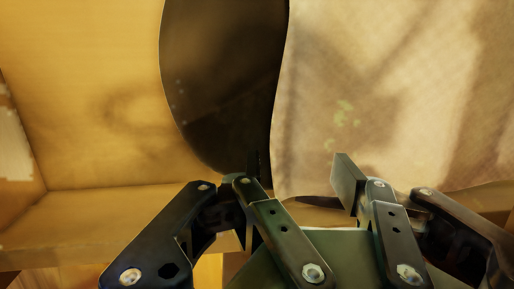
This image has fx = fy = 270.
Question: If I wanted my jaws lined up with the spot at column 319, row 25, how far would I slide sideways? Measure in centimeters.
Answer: 1.2cm to the right

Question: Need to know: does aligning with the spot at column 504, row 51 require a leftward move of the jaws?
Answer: No

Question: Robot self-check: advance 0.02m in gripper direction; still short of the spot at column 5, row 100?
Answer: Yes

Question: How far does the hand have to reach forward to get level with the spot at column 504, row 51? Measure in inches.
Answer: 1.1in

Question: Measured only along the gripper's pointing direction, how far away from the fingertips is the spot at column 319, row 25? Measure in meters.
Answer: 0.014m

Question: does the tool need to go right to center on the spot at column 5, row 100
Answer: No

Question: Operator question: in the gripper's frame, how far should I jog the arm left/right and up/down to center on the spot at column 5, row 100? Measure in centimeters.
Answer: 19.8cm to the left; 3.4cm up

